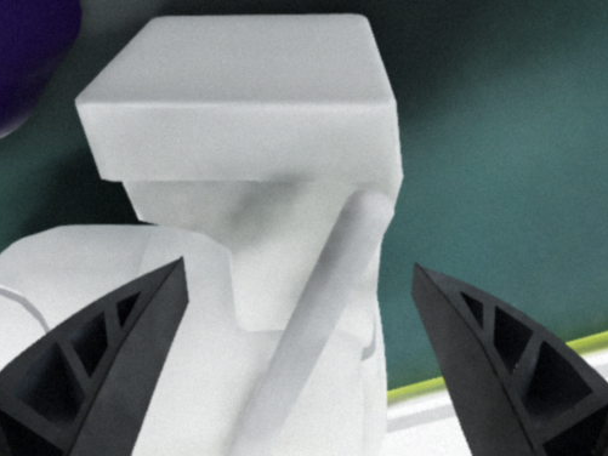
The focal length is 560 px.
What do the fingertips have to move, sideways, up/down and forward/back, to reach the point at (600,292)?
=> right 154 mm / down 90 mm / forward 109 mm
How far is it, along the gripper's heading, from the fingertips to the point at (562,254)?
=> approximately 100 mm
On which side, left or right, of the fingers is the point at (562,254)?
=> right
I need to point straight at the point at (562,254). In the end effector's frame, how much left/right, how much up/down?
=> right 124 mm / down 59 mm
